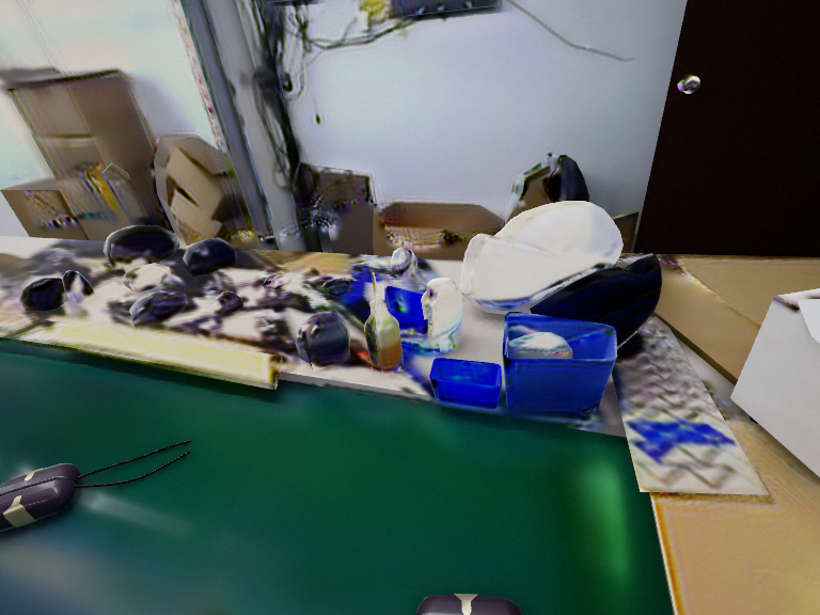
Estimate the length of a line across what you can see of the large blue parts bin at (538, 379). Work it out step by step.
Real span ≈ 13.8 cm
Edges: (503, 360), (612, 369)
Span in the image = √((612 − 503)² + (369 − 360)²) = 109 px
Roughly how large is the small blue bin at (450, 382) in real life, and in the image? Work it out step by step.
Real span ≈ 10.2 cm
Edges: (430, 379), (501, 386)
Span in the image = √((501 − 430)² + (386 − 379)²) = 71 px
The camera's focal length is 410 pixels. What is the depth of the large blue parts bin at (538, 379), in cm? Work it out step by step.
Depth = focal length × real span / span in the image = 410 × 13.8 / 109 = 51.9 cm
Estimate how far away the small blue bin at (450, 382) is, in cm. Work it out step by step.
Depth = focal length × real span / span in the image = 410 × 10.2 / 71 = 58.9 cm
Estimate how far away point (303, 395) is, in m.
0.695
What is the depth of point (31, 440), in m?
0.668
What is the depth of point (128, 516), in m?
0.536
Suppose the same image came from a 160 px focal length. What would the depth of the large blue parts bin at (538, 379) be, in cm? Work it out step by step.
Depth = focal length × real span / span in the image = 160 × 13.8 / 109 = 20.3 cm
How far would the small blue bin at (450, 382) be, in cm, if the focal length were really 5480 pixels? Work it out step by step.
Depth = focal length × real span / span in the image = 5480 × 10.2 / 71 = 787.3 cm
